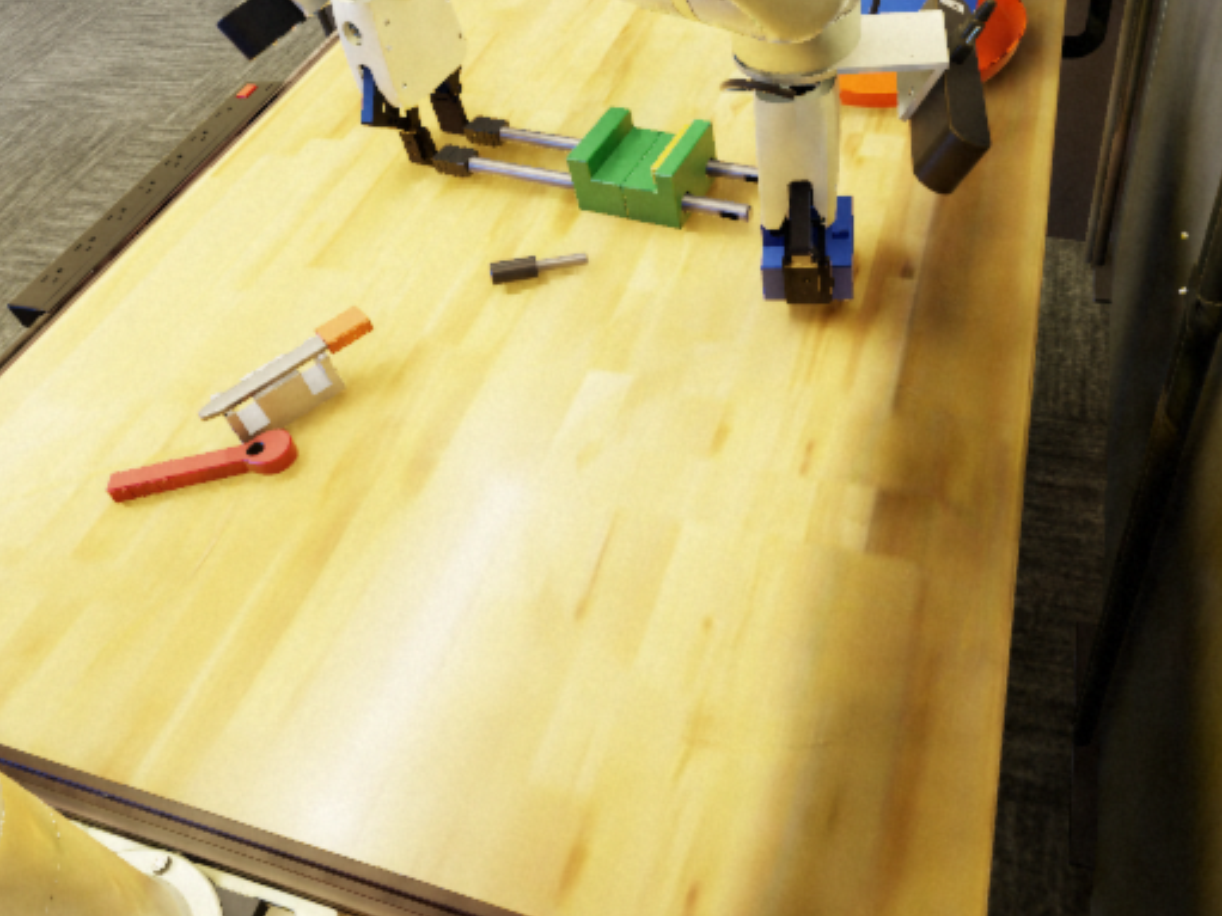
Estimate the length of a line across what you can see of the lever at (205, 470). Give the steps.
True size: about 12.5 cm
Edges: (110, 496), (296, 446)
Size in the image = sqrt((296 - 110)^2 + (496 - 446)^2) = 193 px
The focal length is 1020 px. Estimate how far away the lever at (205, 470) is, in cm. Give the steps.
Distance from the camera = focal length * true size / size in the image = 1020 * 12.5 / 193 = 66.1 cm
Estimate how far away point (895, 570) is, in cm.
57.4
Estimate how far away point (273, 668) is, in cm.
58.0
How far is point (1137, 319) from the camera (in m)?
1.329
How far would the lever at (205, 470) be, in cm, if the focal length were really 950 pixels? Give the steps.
Distance from the camera = focal length * true size / size in the image = 950 * 12.5 / 193 = 61.5 cm
